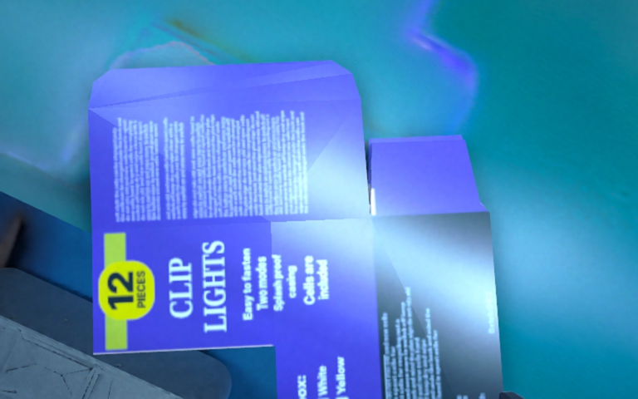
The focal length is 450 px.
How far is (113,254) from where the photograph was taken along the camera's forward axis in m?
0.15

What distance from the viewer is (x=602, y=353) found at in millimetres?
161

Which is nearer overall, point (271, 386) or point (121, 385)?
point (121, 385)

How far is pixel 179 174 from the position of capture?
152 mm

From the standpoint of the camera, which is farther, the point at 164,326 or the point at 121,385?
the point at 121,385

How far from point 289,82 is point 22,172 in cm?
10.1

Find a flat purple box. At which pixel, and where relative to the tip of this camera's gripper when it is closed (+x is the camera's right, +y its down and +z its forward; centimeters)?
(319,258), offset (0.0, -3.3, 4.8)

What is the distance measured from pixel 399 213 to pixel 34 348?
27.28 inches

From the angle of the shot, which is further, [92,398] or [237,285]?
[92,398]

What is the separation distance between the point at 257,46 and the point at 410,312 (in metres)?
0.11

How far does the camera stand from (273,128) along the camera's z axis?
6.05 inches

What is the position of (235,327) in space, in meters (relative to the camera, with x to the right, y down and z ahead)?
(-0.028, 0.042, 0.149)

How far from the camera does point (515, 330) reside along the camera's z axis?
6.34 inches

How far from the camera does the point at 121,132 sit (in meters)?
0.15

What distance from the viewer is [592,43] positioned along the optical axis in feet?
0.54

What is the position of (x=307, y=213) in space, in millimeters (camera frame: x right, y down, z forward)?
(-4, 5, 153)

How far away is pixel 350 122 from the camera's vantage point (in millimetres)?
155

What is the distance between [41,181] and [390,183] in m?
0.12
